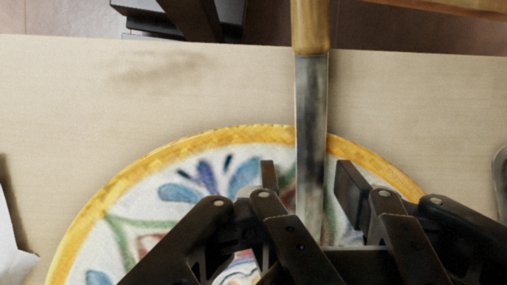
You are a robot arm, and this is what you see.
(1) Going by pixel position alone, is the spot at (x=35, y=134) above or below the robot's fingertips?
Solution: Above
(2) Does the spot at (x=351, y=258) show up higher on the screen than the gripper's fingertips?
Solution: No
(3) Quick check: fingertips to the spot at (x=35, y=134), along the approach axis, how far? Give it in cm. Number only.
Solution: 2.6
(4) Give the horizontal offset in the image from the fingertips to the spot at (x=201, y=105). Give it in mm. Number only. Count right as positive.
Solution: -60
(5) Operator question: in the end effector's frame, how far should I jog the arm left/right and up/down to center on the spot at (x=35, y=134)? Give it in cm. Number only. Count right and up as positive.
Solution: -16.2, 1.7
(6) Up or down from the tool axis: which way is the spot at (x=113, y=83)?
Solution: up
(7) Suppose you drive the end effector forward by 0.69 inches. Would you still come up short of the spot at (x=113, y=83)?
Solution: Yes
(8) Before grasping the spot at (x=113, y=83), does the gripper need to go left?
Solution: Yes
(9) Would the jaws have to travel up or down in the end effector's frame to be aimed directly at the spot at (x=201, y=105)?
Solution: up
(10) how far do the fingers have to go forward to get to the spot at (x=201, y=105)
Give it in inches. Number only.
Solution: 1.2
